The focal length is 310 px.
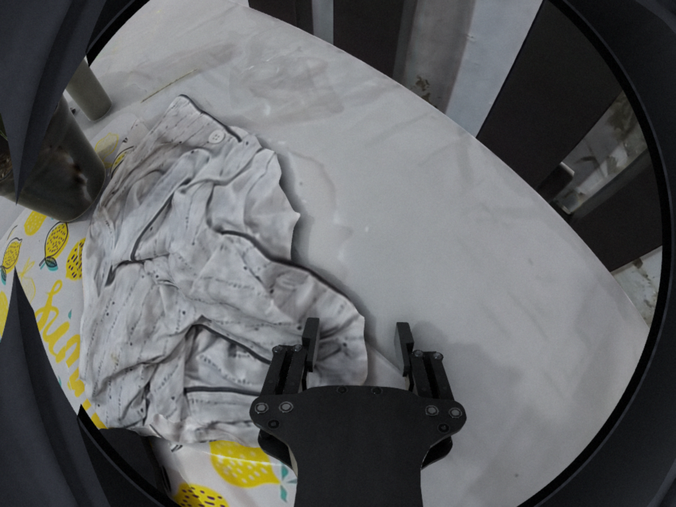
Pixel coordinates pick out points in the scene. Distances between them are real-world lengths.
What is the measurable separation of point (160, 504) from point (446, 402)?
5.16 inches

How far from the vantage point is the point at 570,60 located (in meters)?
0.208

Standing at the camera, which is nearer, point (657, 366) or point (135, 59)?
point (657, 366)

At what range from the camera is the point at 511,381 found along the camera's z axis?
0.596 feet

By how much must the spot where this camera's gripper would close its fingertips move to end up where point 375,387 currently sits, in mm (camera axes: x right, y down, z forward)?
(5, 11, -56)

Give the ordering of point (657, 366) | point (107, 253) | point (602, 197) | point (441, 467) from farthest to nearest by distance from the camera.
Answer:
point (602, 197), point (107, 253), point (441, 467), point (657, 366)

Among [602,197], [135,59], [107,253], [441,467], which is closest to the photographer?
[441,467]

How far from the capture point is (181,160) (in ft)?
0.778

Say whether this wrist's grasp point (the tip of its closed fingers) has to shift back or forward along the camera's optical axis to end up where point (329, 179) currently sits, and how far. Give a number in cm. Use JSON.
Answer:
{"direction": "forward", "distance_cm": 5.6}

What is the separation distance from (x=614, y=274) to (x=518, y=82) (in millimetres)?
433

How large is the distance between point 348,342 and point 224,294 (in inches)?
3.36

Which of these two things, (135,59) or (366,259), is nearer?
(366,259)

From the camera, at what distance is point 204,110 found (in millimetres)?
270

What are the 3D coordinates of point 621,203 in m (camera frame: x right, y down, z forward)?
(0.353, -0.062, 0.270)

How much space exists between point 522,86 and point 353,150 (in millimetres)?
222

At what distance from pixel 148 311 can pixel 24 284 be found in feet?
0.604

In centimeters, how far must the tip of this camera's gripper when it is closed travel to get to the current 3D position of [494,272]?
11.3

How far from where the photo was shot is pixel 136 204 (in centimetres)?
22.1

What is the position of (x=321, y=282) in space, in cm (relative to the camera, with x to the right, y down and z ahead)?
(-1.0, 1.9, 19.8)

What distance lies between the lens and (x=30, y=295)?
196 millimetres

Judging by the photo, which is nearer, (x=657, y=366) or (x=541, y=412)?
(x=657, y=366)

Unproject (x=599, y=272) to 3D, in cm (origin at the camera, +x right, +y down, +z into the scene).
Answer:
(23.4, 1.7, 20.9)

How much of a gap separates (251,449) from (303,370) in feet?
0.261

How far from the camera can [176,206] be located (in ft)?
0.713

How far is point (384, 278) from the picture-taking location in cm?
20.9

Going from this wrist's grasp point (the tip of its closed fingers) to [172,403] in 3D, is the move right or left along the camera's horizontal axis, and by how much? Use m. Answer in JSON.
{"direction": "left", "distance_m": 0.120}

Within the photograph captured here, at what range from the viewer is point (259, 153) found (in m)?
0.236
